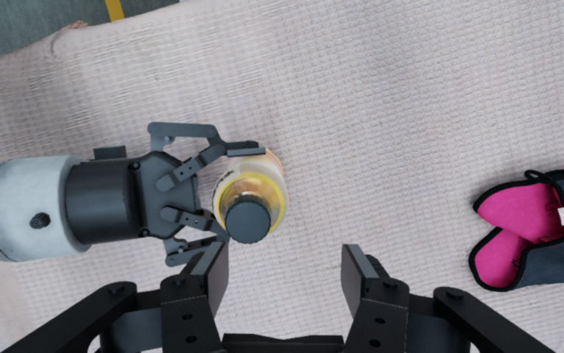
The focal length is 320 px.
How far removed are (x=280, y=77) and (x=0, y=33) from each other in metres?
1.21

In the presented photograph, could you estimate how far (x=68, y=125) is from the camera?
16.06 inches

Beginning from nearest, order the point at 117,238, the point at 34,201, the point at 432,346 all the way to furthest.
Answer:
the point at 432,346, the point at 34,201, the point at 117,238

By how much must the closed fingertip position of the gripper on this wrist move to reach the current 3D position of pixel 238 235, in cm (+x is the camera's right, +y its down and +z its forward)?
(-3.0, -0.2, 6.1)

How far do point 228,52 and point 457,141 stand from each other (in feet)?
1.02

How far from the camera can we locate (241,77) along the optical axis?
15.61 inches

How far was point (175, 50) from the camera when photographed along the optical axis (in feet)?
1.29

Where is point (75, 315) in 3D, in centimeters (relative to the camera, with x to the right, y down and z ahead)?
(-5.7, 3.8, 8.7)

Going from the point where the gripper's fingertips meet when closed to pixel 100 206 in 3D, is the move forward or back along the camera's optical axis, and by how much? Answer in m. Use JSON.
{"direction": "forward", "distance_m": 0.105}

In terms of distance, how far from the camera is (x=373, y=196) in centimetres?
41.8

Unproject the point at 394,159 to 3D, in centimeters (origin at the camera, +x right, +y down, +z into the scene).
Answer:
(14.6, -2.2, 41.0)

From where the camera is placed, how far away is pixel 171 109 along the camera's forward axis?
1.324 feet

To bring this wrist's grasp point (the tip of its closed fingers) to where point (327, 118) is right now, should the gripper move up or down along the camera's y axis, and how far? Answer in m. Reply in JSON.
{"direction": "up", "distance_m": 0.115}

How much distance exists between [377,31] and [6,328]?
2.123 ft

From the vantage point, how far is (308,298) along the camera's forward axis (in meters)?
0.44

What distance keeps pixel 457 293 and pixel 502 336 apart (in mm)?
19

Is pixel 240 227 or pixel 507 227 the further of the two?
pixel 507 227

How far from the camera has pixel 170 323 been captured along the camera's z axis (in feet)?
0.25

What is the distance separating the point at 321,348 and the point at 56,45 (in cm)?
47.6

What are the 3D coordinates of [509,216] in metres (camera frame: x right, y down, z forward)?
(0.279, 0.049, 0.389)

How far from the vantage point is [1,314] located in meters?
0.45

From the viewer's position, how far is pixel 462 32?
1.265 ft

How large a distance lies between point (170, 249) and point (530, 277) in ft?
1.46

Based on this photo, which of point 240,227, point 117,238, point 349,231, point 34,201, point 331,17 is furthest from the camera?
point 349,231

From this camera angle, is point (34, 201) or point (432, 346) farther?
point (34, 201)

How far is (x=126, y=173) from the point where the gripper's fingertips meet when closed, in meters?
0.18

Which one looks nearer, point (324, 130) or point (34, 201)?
point (34, 201)
